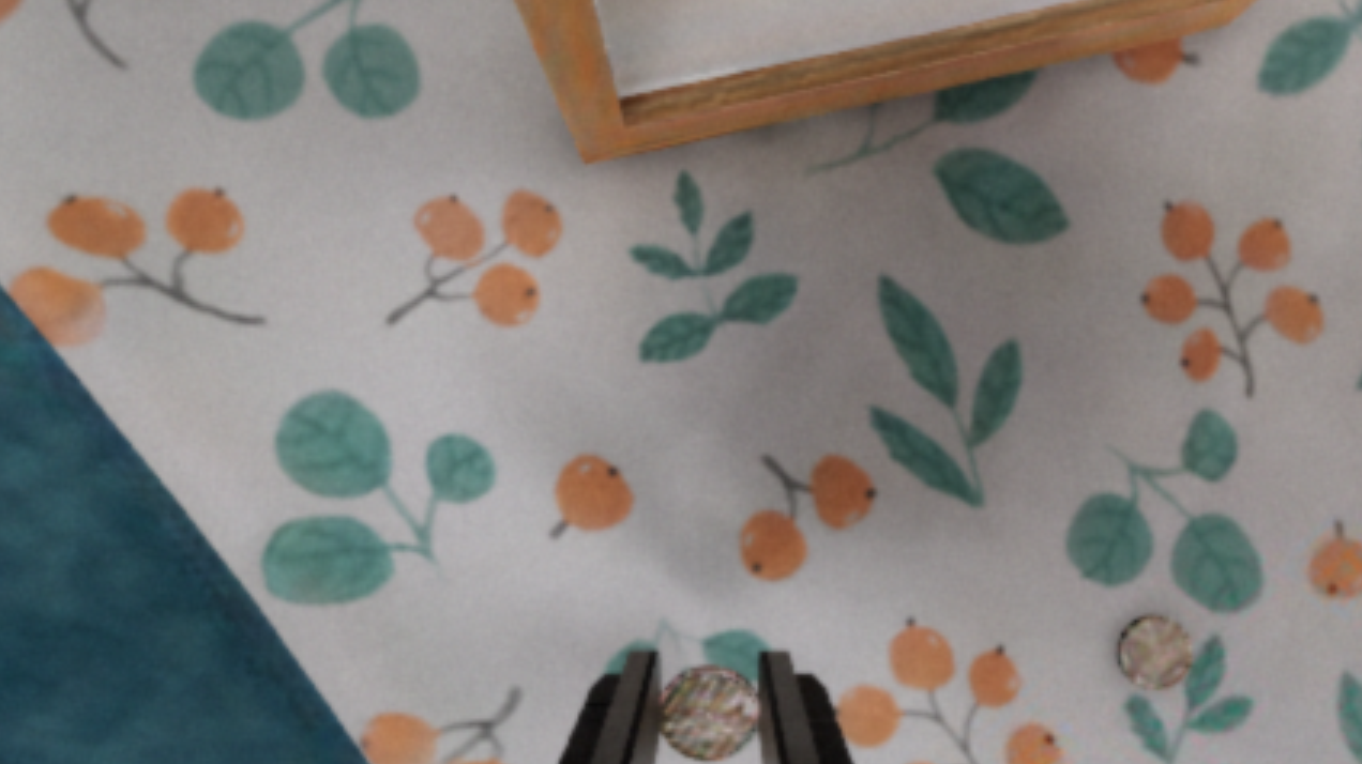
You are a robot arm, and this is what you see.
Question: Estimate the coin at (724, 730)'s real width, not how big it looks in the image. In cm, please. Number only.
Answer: 2.3

